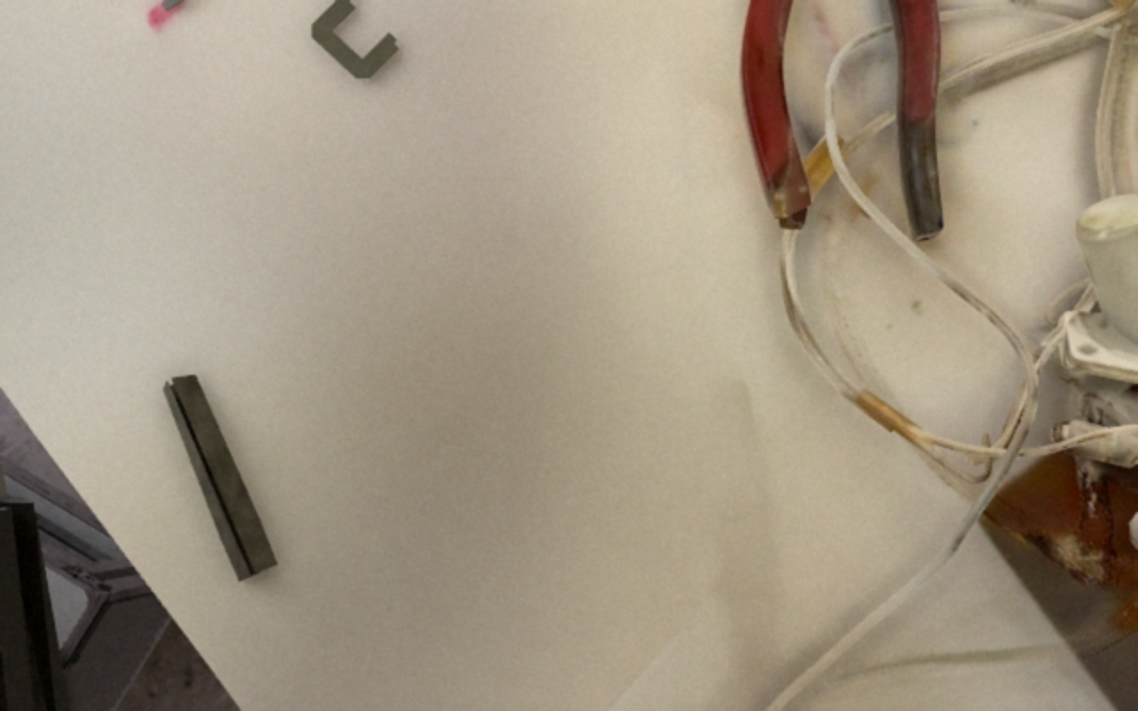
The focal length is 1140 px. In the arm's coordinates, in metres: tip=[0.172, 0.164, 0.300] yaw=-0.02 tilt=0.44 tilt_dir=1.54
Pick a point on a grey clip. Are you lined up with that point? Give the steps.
Grey clip: pixel (386, 45)
Going straight down, the gripper lands at: (589, 522)
Offset right in the image ≈ -0.064 m
Offset up in the image ≈ 0.152 m
Image right, in the arm's axes = (cos(yaw), sin(yaw)) = (cos(-0.02), sin(-0.02)) = (1.000, -0.020)
Image up, in the arm's axes = (-sin(yaw), cos(yaw)) = (0.020, 1.000)
Move = offset right × image right + offset up × image up = -0.064 × (1.000, -0.020) + 0.152 × (0.020, 1.000) = (-0.061, 0.153) m
Target = tip + move = (0.172, 0.164) + (-0.061, 0.153) = (0.111, 0.317) m
Length of the move = √((-0.061)² + 0.153²) = 0.165 m
Lined up (within 0.02 m)? 0.165 ≥ 0.02, so no
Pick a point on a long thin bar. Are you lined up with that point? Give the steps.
Long thin bar: pixel (205, 461)
Going straight down, the gripper lands at: (589, 522)
Offset right in the image ≈ -0.117 m
Offset up in the image ≈ 0.020 m
Image right, in the arm's axes = (cos(yaw), sin(yaw)) = (cos(-0.02), sin(-0.02)) = (1.000, -0.020)
Image up, in the arm's axes = (-sin(yaw), cos(yaw)) = (0.020, 1.000)
Move = offset right × image right + offset up × image up = -0.117 × (1.000, -0.020) + 0.020 × (0.020, 1.000) = (-0.117, 0.022) m
Target = tip + move = (0.172, 0.164) + (-0.117, 0.022) = (0.055, 0.186) m
Length of the move = √((-0.117)² + 0.022²) = 0.119 m
Lined up (within 0.02 m)? 0.119 ≥ 0.02, so no
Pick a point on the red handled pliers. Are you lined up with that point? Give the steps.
Red handled pliers: pixel (758, 25)
Going straight down, the gripper lands at: (589, 522)
Offset right in the image ≈ 0.052 m
Offset up in the image ≈ 0.150 m
Image right, in the arm's axes = (cos(yaw), sin(yaw)) = (cos(-0.02), sin(-0.02)) = (1.000, -0.020)
Image up, in the arm's axes = (-sin(yaw), cos(yaw)) = (0.020, 1.000)
Move = offset right × image right + offset up × image up = 0.052 × (1.000, -0.020) + 0.150 × (0.020, 1.000) = (0.055, 0.149) m
Target = tip + move = (0.172, 0.164) + (0.055, 0.149) = (0.227, 0.313) m
Length of the move = √(0.055² + 0.149²) = 0.159 m
Lined up (within 0.02 m)? 0.159 ≥ 0.02, so no
